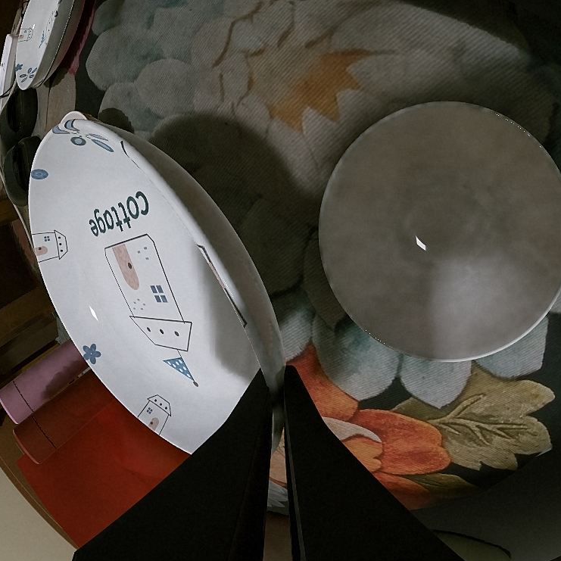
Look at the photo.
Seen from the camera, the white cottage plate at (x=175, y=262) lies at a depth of 0.114 meters.
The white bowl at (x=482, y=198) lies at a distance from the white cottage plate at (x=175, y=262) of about 0.147 meters.
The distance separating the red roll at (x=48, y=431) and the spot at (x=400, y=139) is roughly 0.471 meters.
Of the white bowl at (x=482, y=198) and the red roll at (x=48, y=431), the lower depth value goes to the white bowl.
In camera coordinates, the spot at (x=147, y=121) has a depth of 0.192 meters.
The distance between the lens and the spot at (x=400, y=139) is 0.100 meters.
